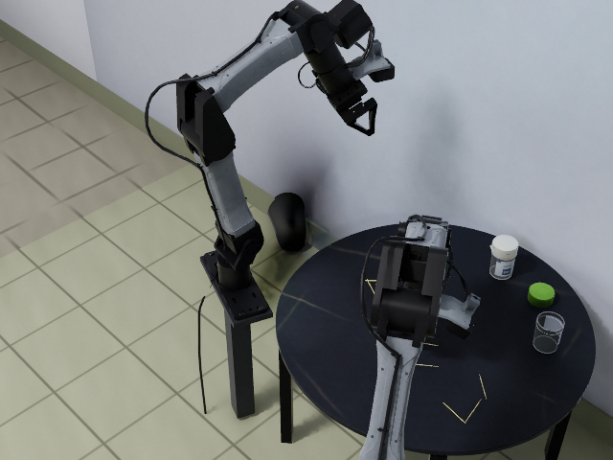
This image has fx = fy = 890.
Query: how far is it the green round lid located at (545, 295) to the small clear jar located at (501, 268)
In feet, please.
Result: 0.3 ft
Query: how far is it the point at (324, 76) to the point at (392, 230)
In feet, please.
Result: 1.5 ft
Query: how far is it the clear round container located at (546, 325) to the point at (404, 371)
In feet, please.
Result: 1.7 ft
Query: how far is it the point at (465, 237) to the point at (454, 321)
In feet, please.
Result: 1.3 ft
